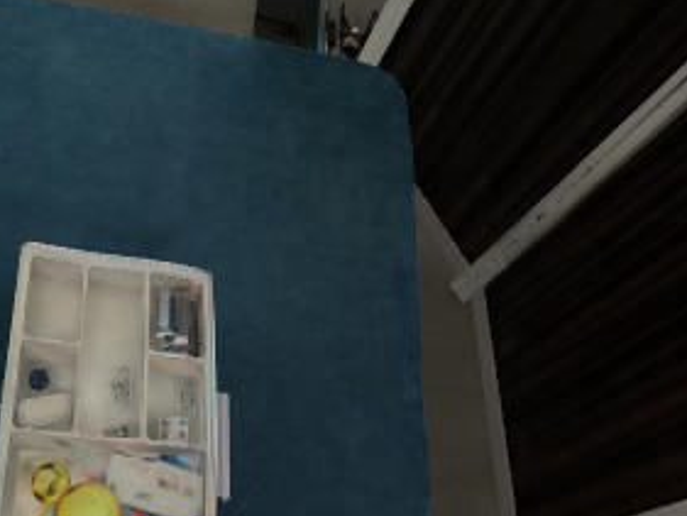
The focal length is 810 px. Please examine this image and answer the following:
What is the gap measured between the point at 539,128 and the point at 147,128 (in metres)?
0.790

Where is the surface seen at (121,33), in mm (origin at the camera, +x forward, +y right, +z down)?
(919, -265, -269)

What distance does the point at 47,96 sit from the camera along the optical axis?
848 mm

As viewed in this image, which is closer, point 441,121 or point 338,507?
point 338,507

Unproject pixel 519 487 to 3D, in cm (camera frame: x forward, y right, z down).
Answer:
(151.1, 29.6, 39.3)

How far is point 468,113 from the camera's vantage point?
1.569 m

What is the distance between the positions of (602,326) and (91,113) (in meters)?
0.854

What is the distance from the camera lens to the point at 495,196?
1.586 meters

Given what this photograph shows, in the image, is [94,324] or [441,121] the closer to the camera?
[94,324]

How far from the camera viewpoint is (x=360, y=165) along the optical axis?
36.73 inches

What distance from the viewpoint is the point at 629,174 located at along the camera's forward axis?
4.250 feet

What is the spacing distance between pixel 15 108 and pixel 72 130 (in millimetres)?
66

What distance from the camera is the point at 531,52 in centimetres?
138.4

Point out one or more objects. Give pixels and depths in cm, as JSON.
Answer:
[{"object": "white drawer organizer", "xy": [72, 311], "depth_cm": 53.0}]

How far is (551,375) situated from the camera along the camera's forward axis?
144.5 cm

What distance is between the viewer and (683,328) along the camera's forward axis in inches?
45.50

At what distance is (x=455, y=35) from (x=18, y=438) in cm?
124.0

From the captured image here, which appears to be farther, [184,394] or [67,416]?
[184,394]
